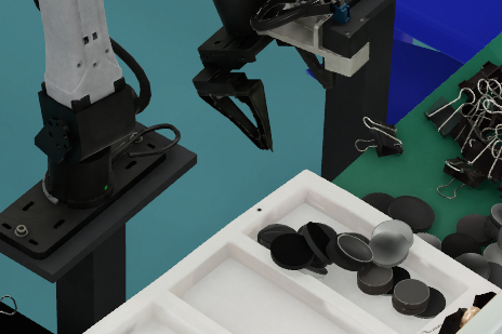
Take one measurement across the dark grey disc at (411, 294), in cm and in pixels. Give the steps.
True size ≈ 3.3 cm
Endpoints: (394, 294), (429, 294)
Apparent size = 429 - 394 = 35 px
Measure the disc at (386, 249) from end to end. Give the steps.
True size ≈ 3.5 cm
Endpoints: (373, 253), (408, 243)
Apparent size = √((408 - 373)² + (253 - 243)²) = 36 px
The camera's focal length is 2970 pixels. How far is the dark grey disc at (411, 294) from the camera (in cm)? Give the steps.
Depth = focal length · true size / apparent size = 2970 · 3.3 / 35 = 280.0 cm
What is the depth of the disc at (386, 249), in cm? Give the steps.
Depth = focal length · true size / apparent size = 2970 · 3.5 / 36 = 288.8 cm
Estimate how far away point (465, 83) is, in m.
3.07
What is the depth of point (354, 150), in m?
3.34
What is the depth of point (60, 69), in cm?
280.1
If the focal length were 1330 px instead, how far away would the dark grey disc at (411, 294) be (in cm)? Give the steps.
Depth = focal length · true size / apparent size = 1330 · 3.3 / 35 = 125.4 cm
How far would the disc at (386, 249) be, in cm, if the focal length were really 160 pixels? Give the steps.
Depth = focal length · true size / apparent size = 160 · 3.5 / 36 = 15.6 cm
